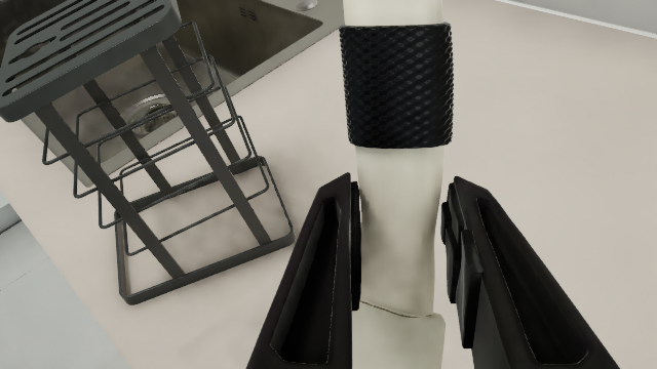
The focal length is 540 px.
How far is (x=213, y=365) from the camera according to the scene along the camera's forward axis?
392 millimetres

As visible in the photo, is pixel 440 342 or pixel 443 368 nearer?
pixel 440 342

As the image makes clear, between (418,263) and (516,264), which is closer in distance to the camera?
(516,264)

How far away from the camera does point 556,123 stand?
0.510 meters

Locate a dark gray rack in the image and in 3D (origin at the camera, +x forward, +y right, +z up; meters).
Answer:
(40, 105), at (0.317, -0.169, 0.047)

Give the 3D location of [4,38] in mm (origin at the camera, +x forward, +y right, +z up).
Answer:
(1071, -642, 290)

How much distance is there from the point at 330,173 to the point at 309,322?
427 mm

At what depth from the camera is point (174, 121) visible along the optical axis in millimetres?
629

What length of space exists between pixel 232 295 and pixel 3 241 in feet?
5.442

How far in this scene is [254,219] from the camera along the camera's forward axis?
1.413 ft

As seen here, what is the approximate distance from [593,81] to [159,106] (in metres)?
0.781

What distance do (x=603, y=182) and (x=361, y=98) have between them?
0.405 m

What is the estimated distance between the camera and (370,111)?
0.356 ft

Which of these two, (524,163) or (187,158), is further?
(187,158)

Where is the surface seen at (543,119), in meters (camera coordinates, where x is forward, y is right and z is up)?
(0.517, 0.206, 0.062)

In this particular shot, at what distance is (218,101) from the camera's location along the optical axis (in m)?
0.642

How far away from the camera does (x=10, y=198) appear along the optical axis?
0.582m

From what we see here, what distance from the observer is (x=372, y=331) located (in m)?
0.133
